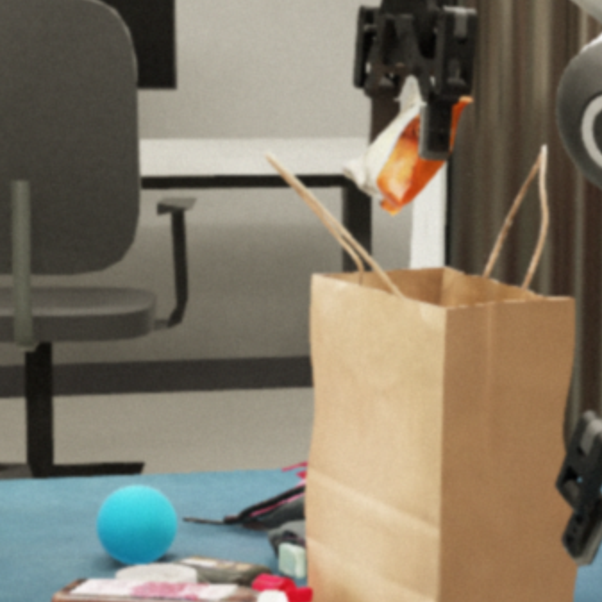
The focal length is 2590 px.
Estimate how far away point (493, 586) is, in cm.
176.0
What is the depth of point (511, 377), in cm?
175.5
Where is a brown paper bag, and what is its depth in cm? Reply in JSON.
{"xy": [415, 442], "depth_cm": 174.3}
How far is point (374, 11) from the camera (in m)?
1.86
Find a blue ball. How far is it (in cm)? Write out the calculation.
Position in the image: (125, 538)
Edge pixels: (96, 525), (176, 525)
Size in pixels = 176 − 96 = 80 px
Physical size ≈ 6.2 cm
Distance from the camera = focal length × physical size / size in pixels = 2590 × 6.2 / 80 = 200.7 cm
